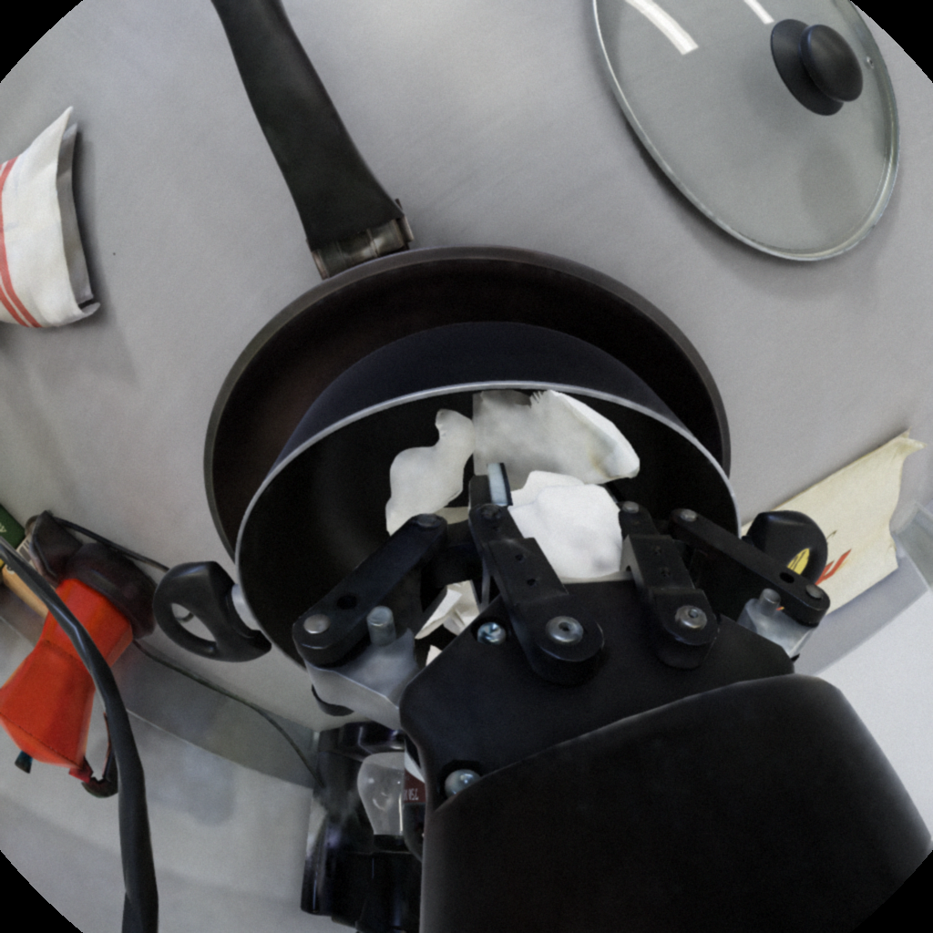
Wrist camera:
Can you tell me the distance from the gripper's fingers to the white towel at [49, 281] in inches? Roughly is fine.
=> About 12 inches from the white towel at [49, 281].
